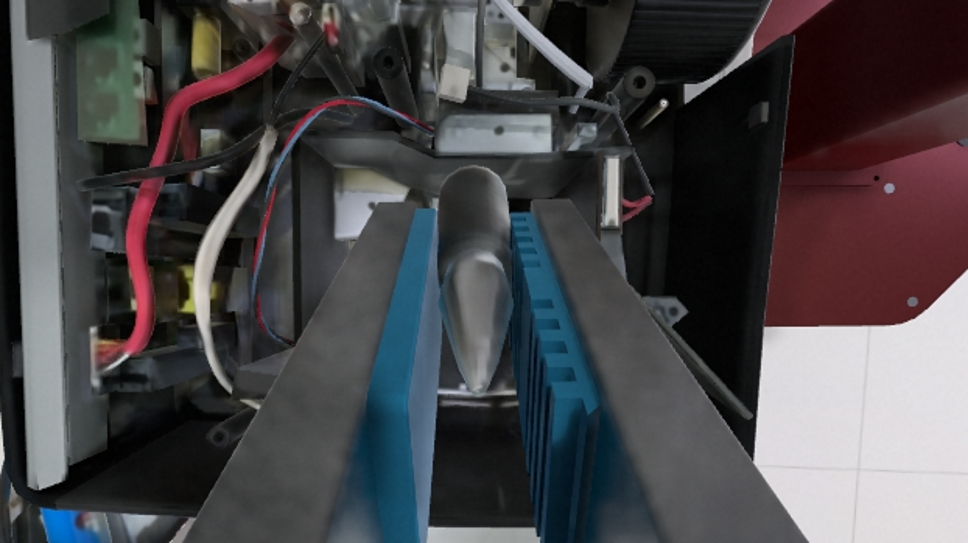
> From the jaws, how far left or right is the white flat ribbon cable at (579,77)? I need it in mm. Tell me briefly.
36 millimeters right, more or less.
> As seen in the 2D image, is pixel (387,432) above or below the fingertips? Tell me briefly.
Pixel (387,432) appears below the fingertips in the 2D image.
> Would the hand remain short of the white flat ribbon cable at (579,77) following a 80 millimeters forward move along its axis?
Yes.
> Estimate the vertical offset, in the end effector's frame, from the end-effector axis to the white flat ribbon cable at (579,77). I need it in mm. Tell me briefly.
Estimate: 19 millimeters up.
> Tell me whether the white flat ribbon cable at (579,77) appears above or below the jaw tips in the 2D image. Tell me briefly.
The white flat ribbon cable at (579,77) appears above the jaw tips in the 2D image.
